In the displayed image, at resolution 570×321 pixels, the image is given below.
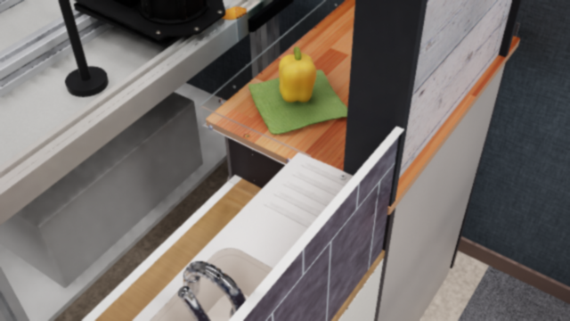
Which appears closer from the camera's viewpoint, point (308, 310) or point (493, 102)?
point (308, 310)

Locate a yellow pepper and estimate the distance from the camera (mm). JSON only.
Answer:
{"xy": [297, 81], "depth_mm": 786}

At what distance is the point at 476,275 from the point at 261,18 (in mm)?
670

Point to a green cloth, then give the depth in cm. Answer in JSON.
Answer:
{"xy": [321, 105], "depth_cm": 81.4}

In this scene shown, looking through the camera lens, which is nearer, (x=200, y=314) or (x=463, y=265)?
(x=200, y=314)

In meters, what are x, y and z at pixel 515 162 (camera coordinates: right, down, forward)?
(0.401, 0.004, 1.104)

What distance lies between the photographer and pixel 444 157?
82.2cm

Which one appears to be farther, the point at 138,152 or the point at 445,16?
the point at 138,152

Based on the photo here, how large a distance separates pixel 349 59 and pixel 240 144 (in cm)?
21.6

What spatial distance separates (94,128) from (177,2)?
0.759ft

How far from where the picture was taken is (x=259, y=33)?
45.27 inches

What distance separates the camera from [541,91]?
0.992 meters

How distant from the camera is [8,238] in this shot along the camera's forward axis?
1.043 m

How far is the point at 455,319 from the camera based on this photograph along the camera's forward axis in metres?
1.195

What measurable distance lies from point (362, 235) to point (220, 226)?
0.204m

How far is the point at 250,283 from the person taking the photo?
659 mm

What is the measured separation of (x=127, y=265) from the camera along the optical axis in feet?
4.256

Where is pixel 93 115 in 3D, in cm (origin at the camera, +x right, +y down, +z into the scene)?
(-24.7, -5.8, 81.6)

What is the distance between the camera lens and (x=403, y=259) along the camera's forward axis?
2.819 ft
